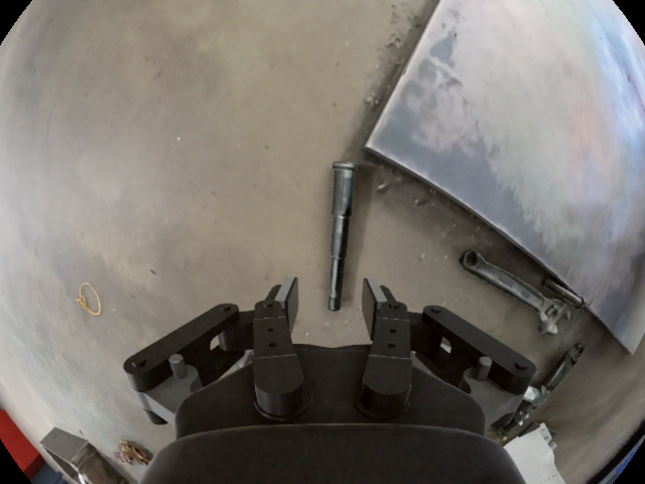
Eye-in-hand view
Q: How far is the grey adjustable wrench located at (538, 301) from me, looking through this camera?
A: 28.2cm
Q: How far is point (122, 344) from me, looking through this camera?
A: 33.1cm
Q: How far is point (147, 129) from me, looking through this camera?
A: 26.4cm
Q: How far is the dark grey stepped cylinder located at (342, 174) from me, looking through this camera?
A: 24.7cm
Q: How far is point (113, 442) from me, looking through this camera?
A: 42.3cm
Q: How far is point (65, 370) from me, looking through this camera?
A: 37.4cm
